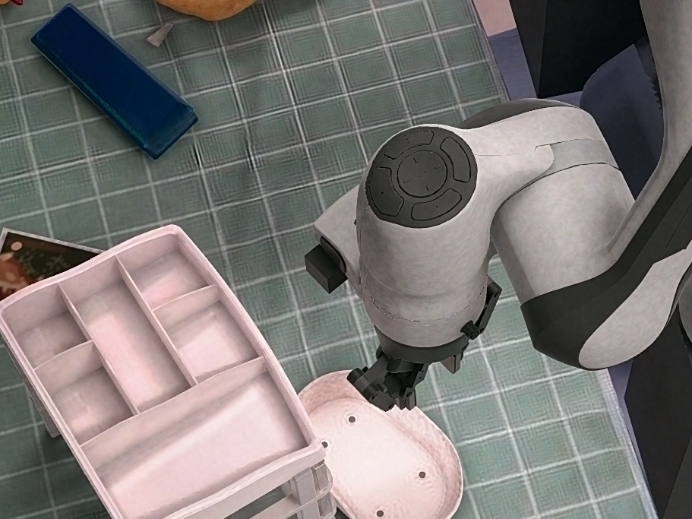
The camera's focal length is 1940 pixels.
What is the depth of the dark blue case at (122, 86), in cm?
178.5
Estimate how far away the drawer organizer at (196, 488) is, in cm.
140.3
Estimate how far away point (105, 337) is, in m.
1.45
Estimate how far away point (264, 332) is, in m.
1.65
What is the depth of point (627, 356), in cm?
125.4
